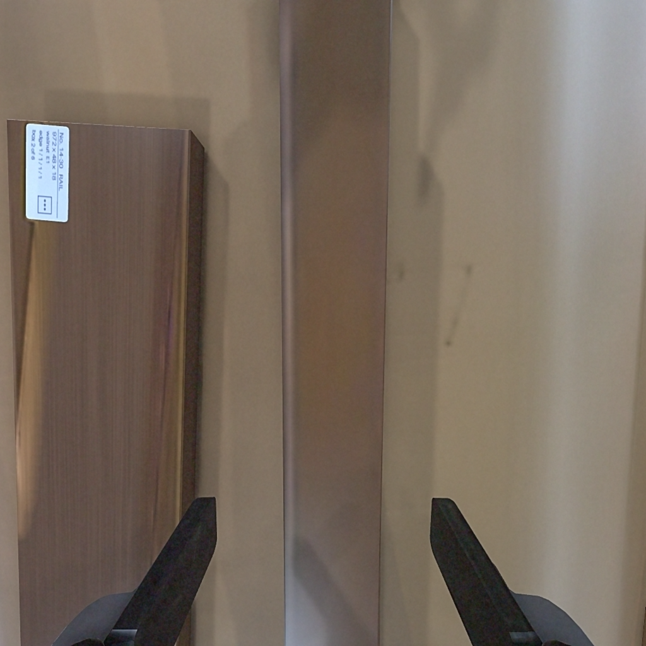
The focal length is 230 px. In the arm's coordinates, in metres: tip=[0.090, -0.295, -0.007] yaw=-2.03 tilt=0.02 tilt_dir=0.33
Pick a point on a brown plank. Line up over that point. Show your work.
Brown plank: pixel (320, 238)
Spot straight below the gripper: (323, 463)
Offset right in the picture: about 0.000 m
Offset up in the picture: about 0.114 m
Picture right, in the arm's axes = (cos(yaw), sin(yaw)) = (cos(-2.03), sin(-2.03)) = (-0.443, -0.896)
Picture up, in the arm's axes = (-sin(yaw), cos(yaw)) = (0.896, -0.443)
Move = offset right * picture right + offset up * picture up = 0.000 * (-0.443, -0.896) + 0.114 * (0.896, -0.443) = (0.102, -0.051) m
Goal = tip + move = (0.090, -0.295) + (0.102, -0.051) = (0.192, -0.346) m
Length of the move = sqrt(0.102^2 + (-0.051)^2) = 0.114 m
Lined up before the move (within 0.02 m)? 0.114 >= 0.02, so no
